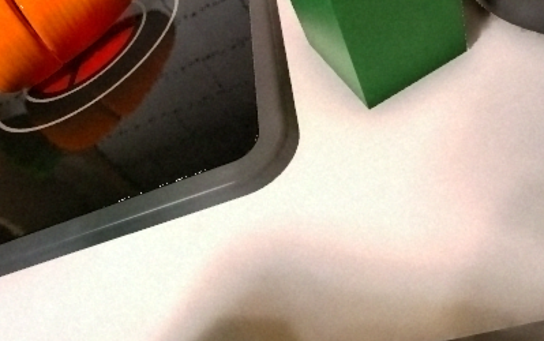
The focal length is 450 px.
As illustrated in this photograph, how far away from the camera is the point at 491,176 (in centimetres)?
8.4

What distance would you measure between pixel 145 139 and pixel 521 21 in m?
0.098

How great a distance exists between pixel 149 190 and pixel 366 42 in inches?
2.49

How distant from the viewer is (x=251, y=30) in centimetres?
14.2

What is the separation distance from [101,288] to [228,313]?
1.44 inches

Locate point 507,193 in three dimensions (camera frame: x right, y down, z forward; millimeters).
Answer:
(42, 4, 81)

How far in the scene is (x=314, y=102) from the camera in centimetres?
11.6

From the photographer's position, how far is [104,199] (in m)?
0.120

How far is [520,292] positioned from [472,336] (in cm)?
1.0

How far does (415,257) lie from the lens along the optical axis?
3.18 inches

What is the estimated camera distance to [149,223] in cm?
11.2

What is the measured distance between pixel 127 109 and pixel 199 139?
0.124 feet

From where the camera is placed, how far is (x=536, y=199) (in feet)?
0.256

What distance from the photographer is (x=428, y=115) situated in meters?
0.098

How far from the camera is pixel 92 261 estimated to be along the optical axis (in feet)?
0.373

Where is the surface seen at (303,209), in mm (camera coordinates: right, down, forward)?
(7, 8, 97)

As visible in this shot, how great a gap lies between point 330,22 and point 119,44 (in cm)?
10.9

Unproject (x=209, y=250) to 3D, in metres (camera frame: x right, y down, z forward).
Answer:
(-0.014, 0.018, 0.101)
